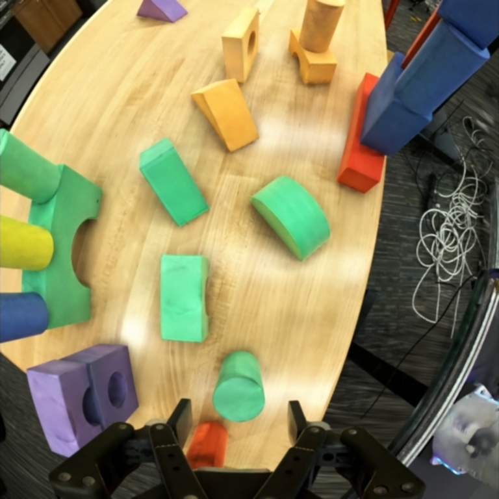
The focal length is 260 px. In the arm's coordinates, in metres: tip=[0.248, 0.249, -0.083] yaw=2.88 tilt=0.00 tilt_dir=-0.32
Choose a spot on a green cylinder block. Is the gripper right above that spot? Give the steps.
Green cylinder block: pixel (231, 395)
Where the gripper would land: (240, 403)
Error right in the picture ≈ -0.007 m
Error up in the picture ≈ 0.006 m
Picture right, in the arm's axes = (cos(yaw), sin(yaw)) = (cos(2.88), sin(2.88)) = (-0.966, 0.259)
Picture up, in the arm's axes = (-sin(yaw), cos(yaw)) = (-0.259, -0.966)
Move = error right × picture right + error up × picture up = -0.007 × (-0.966, 0.259) + 0.006 × (-0.259, -0.966) = (0.005, -0.008) m
Target = tip + move = (0.248, 0.249) + (0.005, -0.008) = (0.253, 0.241) m
Length of the move = √(0.005² + (-0.008)²) = 0.009 m
Lined up (within 0.02 m)? 0.009 < 0.02, so yes
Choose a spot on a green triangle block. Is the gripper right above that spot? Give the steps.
Green triangle block: pixel (171, 189)
Where the gripper would land: (240, 403)
Error right in the picture ≈ -0.067 m
Error up in the picture ≈ 0.174 m
Picture right, in the arm's axes = (cos(yaw), sin(yaw)) = (cos(2.88), sin(2.88)) = (-0.966, 0.259)
Picture up, in the arm's axes = (-sin(yaw), cos(yaw)) = (-0.259, -0.966)
Move = error right × picture right + error up × picture up = -0.067 × (-0.966, 0.259) + 0.174 × (-0.259, -0.966) = (0.020, -0.185) m
Target = tip + move = (0.248, 0.249) + (0.020, -0.185) = (0.268, 0.064) m
Length of the move = √(0.020² + (-0.185)²) = 0.186 m
Lined up (within 0.02 m)? 0.186 ≥ 0.02, so no
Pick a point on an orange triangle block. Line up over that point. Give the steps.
Orange triangle block: pixel (216, 105)
Where the gripper would land: (240, 403)
Error right in the picture ≈ -0.027 m
Error up in the picture ≈ 0.261 m
Picture right, in the arm's axes = (cos(yaw), sin(yaw)) = (cos(2.88), sin(2.88)) = (-0.966, 0.259)
Picture up, in the arm's axes = (-sin(yaw), cos(yaw)) = (-0.259, -0.966)
Move = error right × picture right + error up × picture up = -0.027 × (-0.966, 0.259) + 0.261 × (-0.259, -0.966) = (-0.042, -0.259) m
Target = tip + move = (0.248, 0.249) + (-0.042, -0.259) = (0.206, -0.010) m
Length of the move = √((-0.042)² + (-0.259)²) = 0.262 m
Lined up already (within 0.02 m)? 0.262 ≥ 0.02, so no
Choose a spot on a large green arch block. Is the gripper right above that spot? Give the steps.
Large green arch block: pixel (70, 299)
Where the gripper would land: (240, 403)
Error right in the picture ≈ -0.170 m
Error up in the picture ≈ 0.067 m
Picture right, in the arm's axes = (cos(yaw), sin(yaw)) = (cos(2.88), sin(2.88)) = (-0.966, 0.259)
Picture up, in the arm's axes = (-sin(yaw), cos(yaw)) = (-0.259, -0.966)
Move = error right × picture right + error up × picture up = -0.170 × (-0.966, 0.259) + 0.067 × (-0.259, -0.966) = (0.147, -0.109) m
Target = tip + move = (0.248, 0.249) + (0.147, -0.109) = (0.395, 0.140) m
Length of the move = √(0.147² + (-0.109)²) = 0.183 m
Lined up (within 0.02 m)? 0.183 ≥ 0.02, so no
